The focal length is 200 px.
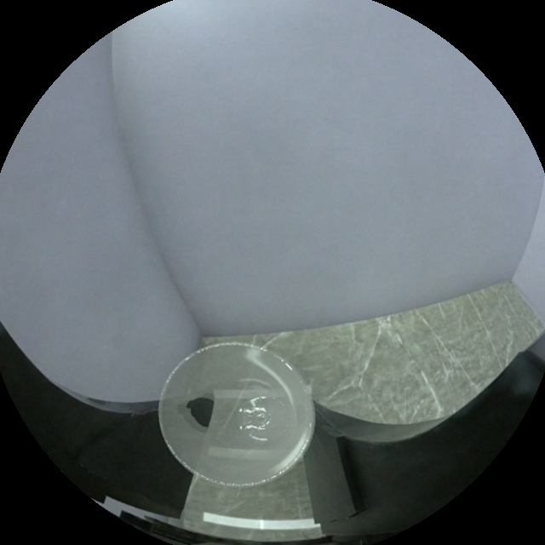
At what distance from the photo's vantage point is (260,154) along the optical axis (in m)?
0.241

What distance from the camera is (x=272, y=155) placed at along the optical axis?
24.2cm

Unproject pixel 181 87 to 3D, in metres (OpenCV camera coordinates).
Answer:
(-0.127, -0.259, 0.172)

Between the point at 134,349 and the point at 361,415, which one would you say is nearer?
the point at 134,349

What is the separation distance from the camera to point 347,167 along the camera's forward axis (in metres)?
0.249

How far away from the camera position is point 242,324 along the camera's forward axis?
43.6 centimetres

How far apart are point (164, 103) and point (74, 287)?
26.9 cm

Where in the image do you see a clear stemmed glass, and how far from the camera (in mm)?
(256, 433), 115 mm

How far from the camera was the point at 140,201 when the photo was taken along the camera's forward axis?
268 millimetres

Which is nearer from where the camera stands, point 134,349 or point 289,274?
point 134,349

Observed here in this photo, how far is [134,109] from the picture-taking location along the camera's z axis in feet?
0.586

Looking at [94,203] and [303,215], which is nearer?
[94,203]

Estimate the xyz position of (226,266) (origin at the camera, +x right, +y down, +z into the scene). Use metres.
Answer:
(-0.080, -0.010, 0.347)

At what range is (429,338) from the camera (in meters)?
0.348

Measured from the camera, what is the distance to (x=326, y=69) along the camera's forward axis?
162 millimetres

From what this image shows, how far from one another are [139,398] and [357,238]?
0.430 metres

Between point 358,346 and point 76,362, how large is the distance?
47.5cm

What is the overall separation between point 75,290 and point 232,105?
298 mm
